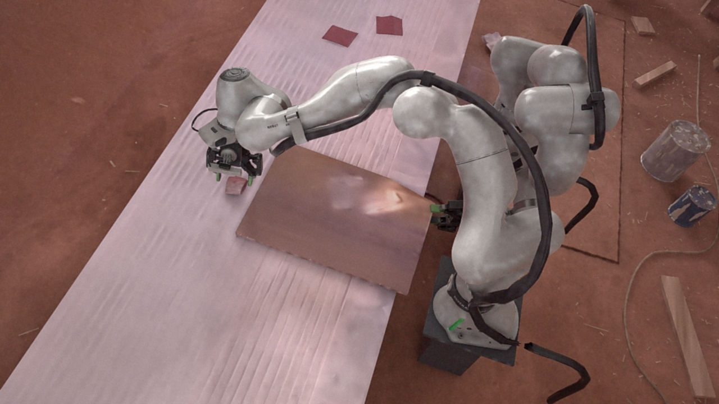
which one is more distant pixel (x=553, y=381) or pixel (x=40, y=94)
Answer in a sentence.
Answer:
The more distant is pixel (x=40, y=94).
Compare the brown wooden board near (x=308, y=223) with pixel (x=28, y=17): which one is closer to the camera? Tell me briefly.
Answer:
Closer: the brown wooden board near (x=308, y=223)
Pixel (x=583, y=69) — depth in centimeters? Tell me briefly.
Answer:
Looks like 122cm.
